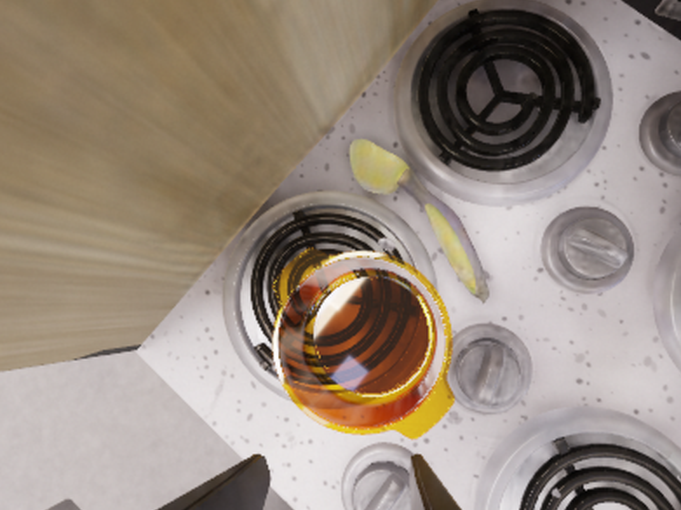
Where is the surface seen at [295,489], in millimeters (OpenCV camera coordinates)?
(-25, 146, 223)

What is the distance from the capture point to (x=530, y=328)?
0.673 ft

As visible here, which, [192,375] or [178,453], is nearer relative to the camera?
[192,375]

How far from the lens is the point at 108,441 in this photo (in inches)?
36.37

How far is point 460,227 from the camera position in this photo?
0.217m

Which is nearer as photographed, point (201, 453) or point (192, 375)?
point (192, 375)

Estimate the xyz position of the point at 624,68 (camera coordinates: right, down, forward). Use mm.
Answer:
(183, -118, 214)

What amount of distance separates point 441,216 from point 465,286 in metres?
0.045

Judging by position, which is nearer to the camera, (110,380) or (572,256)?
(572,256)

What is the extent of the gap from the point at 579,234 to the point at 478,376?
10.0cm

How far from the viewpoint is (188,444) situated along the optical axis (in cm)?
87.9

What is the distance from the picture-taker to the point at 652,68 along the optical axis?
0.210m

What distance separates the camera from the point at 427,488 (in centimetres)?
6.9

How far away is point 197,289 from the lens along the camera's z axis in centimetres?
25.7

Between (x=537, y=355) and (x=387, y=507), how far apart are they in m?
0.121

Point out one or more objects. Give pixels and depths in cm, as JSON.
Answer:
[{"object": "orange container", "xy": [377, 324], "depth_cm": 20.6}]

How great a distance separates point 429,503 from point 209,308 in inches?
8.44

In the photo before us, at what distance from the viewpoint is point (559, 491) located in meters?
0.173
